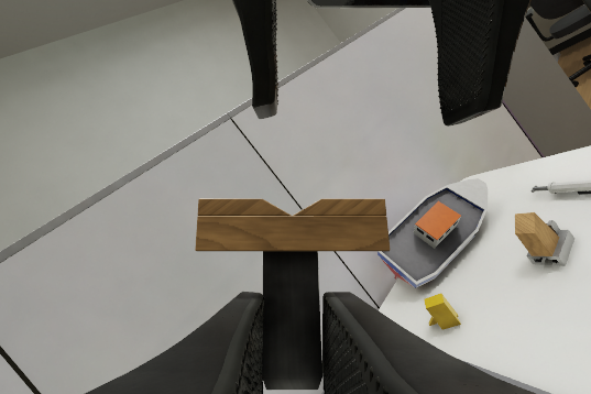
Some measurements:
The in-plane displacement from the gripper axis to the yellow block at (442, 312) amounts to 217 mm to the right and 147 mm down.
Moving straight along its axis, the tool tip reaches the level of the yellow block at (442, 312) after 303 mm.
